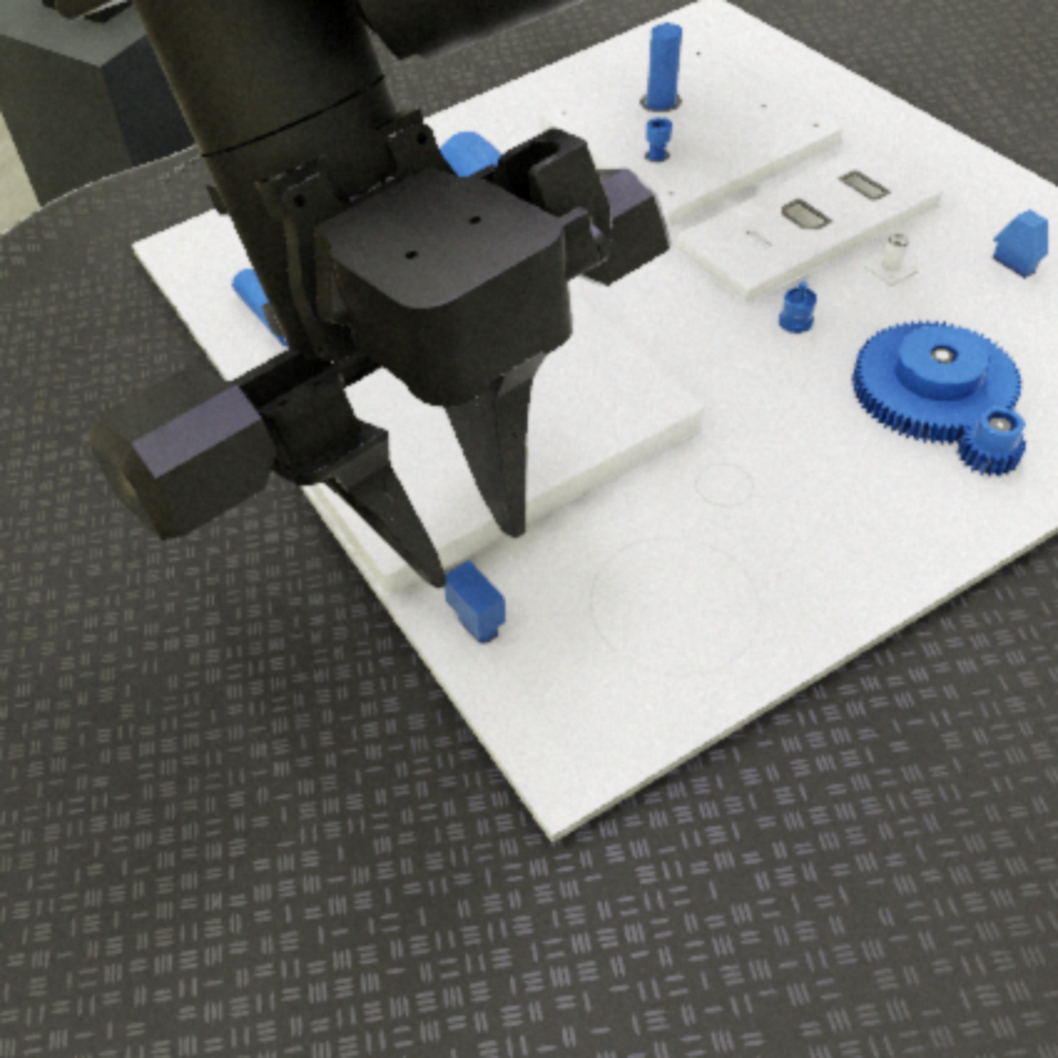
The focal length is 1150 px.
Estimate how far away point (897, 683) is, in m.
0.40
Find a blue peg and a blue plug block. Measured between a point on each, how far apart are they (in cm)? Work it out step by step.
Blue peg: at (658, 70), depth ≈ 59.2 cm
Blue plug block: at (464, 583), depth ≈ 41.0 cm
Gap across the image ≈ 27.6 cm
Depth gap = 59.2 - 41.0 = 18.2 cm
Distance = √(gap across the image² + depth gap²) = √(27.6² + 18.2²) = 33.1 cm
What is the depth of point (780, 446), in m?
0.47
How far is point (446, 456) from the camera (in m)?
0.47
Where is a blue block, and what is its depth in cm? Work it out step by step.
Location: (1016, 240)
Opposite edges: (1006, 268), (1040, 214)
Size in pixels = √((1040 - 1006)² + (268 - 214)²) = 64 px
Physical size ≈ 2.7 cm
Distance from the camera = focal length × physical size / size in pixels = 1150 × 2.7 / 64 = 48.5 cm
